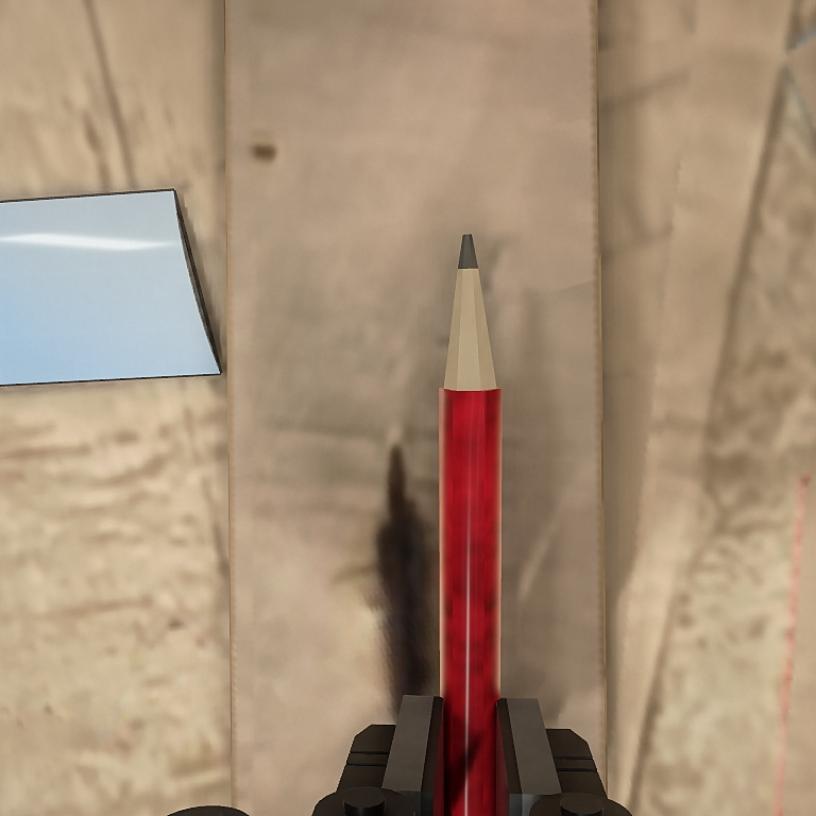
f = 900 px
If the hand keeps moving straight where it points, how far until the fingertips are level with the long blue strip? I need it in mm. Tell me briefly.
Something like 31 mm.

How far must the end effector travel sideways and vertically to aim directly at the long blue strip? I need it in mm. Answer in a sentence.
Go 80 mm left and 74 mm up.

